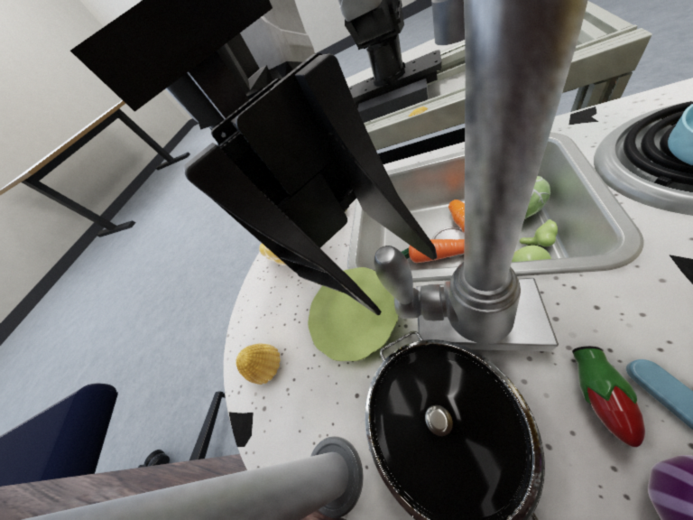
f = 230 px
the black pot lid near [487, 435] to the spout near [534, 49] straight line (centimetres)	16.9
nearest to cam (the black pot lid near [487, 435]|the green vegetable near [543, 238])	black pot lid
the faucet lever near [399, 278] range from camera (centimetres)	13.4
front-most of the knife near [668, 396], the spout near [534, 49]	spout
